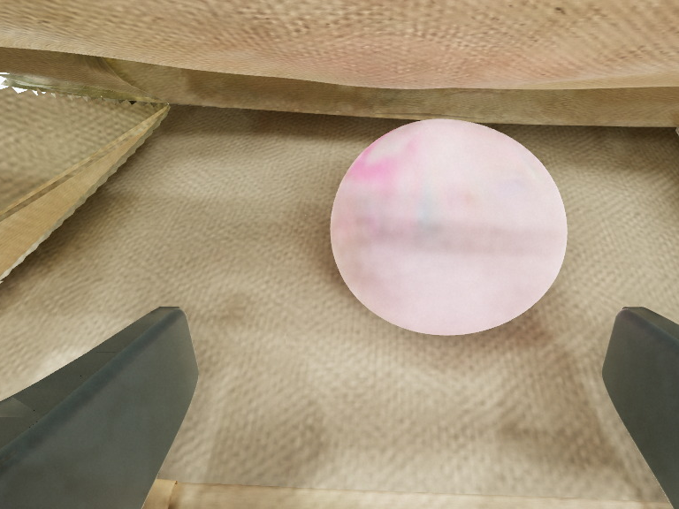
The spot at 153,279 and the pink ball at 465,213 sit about 10.7cm from each other.
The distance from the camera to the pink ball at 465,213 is 10.5cm.
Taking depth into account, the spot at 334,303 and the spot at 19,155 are 9.9cm apart.
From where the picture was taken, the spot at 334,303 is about 14.6cm away.
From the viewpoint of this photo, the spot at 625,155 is 19.4cm away.
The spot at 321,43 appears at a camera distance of 10.8cm.
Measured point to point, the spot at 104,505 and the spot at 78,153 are 11.3cm apart.
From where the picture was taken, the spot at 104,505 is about 8.0cm away.
